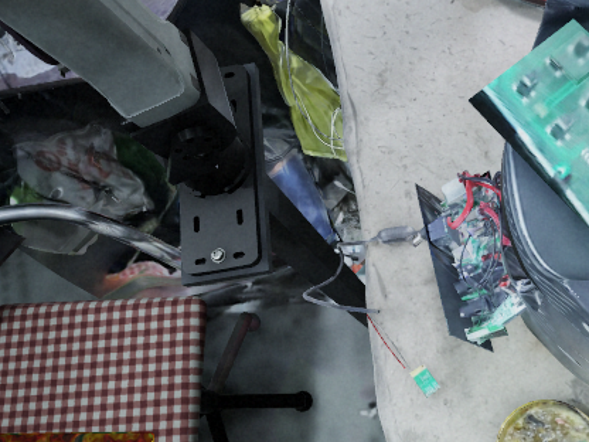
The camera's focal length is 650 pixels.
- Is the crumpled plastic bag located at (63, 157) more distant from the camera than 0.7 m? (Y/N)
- Y
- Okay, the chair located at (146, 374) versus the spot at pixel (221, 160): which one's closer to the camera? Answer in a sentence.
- Between the spot at pixel (221, 160) and the chair located at (146, 374), the nearer to the camera turns out to be the spot at pixel (221, 160).
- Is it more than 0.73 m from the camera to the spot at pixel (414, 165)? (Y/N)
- N
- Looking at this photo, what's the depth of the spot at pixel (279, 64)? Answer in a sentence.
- In camera coordinates, the spot at pixel (279, 64) has a depth of 1.076 m.
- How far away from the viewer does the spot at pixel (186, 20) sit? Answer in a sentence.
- The estimated depth of the spot at pixel (186, 20) from the camera is 1.084 m.
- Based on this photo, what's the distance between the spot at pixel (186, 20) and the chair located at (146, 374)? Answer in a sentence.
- The segment joining the spot at pixel (186, 20) and the chair located at (146, 374) has a length of 0.567 m.
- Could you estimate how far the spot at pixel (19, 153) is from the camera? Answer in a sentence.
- The camera sees the spot at pixel (19, 153) at a depth of 1.162 m.
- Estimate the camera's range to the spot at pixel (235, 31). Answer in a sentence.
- The spot at pixel (235, 31) appears at a camera distance of 1.123 m.
